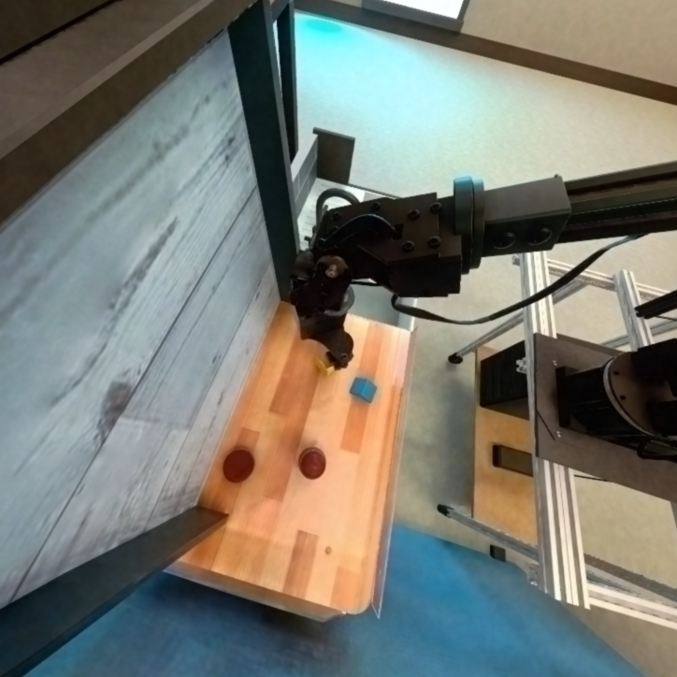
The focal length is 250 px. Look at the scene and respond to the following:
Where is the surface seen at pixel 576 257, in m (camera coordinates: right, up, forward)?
(1.263, 0.438, 1.371)

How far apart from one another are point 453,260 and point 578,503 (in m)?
1.252

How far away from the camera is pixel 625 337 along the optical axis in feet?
2.214

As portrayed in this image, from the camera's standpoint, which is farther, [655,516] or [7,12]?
[655,516]

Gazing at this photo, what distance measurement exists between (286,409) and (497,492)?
2.283 ft

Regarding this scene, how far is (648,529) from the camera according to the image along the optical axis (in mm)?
899

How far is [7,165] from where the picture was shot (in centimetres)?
6.1

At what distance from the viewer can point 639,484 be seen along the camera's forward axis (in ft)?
1.138

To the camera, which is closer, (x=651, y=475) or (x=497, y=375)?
(x=651, y=475)

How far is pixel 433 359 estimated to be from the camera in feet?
3.437

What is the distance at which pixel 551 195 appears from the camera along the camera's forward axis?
11.4 centimetres

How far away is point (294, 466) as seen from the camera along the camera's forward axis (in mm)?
364

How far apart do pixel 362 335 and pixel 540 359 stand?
0.278 metres

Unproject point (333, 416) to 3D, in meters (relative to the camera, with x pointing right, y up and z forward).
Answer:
(-0.010, -0.119, 0.396)

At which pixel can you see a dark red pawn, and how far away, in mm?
(315,463), 292 mm

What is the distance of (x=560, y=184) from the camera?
0.115m

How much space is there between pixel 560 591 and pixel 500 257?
4.457 feet

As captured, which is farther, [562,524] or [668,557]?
[668,557]
